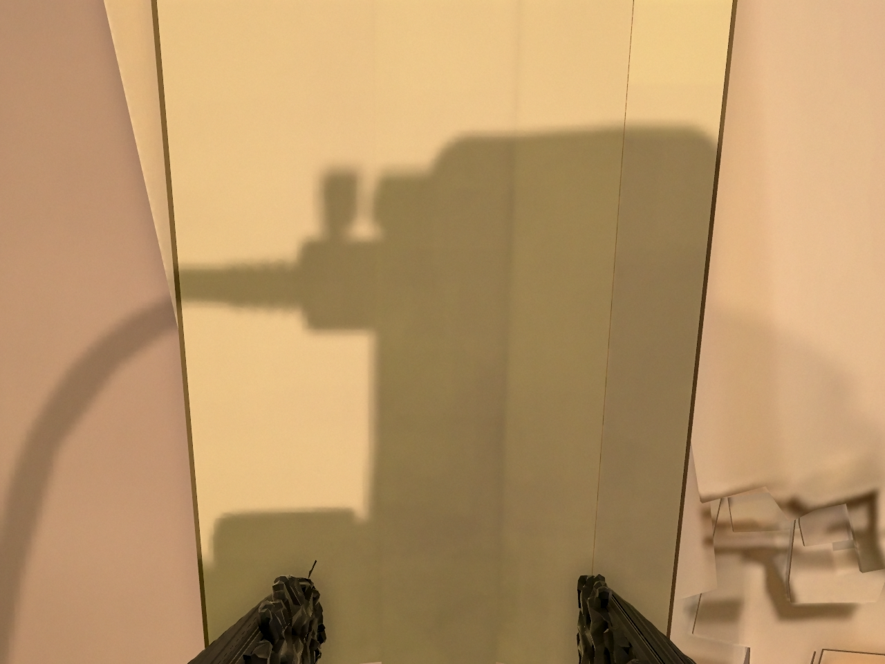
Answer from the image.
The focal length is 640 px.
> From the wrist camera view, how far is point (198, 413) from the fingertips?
4.8cm.
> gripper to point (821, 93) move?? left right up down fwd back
Right by 6.1cm / up by 7.2cm / forward by 3.9cm.
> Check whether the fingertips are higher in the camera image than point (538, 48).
No.
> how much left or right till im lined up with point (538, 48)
Right by 1.3cm.
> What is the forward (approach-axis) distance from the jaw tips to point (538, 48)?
2.5cm.
